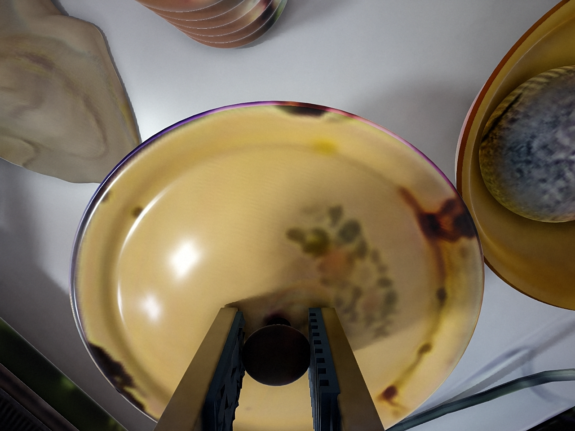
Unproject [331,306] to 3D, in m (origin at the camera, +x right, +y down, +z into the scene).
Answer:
(0.016, 0.032, 0.108)

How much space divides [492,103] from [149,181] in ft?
0.614

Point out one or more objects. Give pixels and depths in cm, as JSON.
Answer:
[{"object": "dark power cord", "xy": [549, 376], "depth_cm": 19.3}]

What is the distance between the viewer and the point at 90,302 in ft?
0.377

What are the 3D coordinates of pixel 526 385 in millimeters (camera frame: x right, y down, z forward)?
(161, 115, 206)

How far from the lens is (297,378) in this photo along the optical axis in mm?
96

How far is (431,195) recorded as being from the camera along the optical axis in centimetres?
10.3

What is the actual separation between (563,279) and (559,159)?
0.202ft

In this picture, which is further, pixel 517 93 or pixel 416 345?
pixel 517 93

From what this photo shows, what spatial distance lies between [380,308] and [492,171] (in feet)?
0.385

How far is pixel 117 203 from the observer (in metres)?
0.103

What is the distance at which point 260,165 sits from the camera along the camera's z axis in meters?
0.101

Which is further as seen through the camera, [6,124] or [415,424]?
[415,424]

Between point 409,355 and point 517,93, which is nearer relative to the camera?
point 409,355

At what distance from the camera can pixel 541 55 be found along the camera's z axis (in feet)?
0.520

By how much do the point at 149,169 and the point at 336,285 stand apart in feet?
0.241

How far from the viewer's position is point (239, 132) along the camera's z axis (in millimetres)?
96

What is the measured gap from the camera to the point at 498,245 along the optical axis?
6.61 inches
